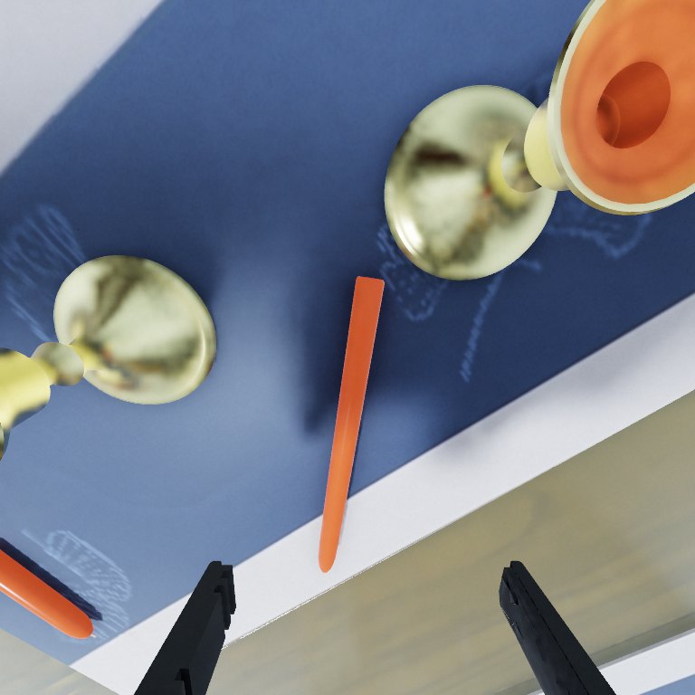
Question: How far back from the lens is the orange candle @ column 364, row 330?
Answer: approx. 11 centimeters

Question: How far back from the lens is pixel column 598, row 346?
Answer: approx. 13 centimeters

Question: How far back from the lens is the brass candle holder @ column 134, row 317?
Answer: approx. 11 centimeters

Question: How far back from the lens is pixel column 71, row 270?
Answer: approx. 12 centimeters

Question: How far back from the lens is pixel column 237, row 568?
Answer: approx. 17 centimeters

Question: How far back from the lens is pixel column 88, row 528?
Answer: approx. 16 centimeters

